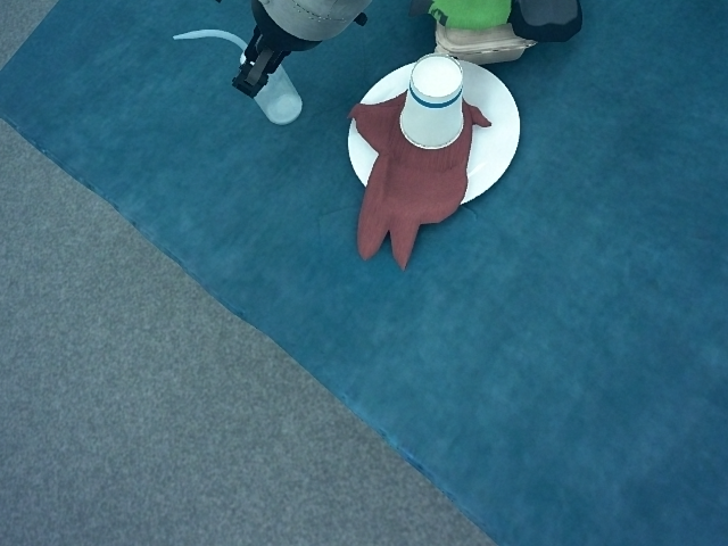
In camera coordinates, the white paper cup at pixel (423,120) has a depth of 56.3 centimeters.
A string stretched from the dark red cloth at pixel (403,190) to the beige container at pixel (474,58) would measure 18.5 centimeters.
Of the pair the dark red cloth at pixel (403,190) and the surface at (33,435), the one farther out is the surface at (33,435).
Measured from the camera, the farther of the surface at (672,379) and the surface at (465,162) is the surface at (465,162).
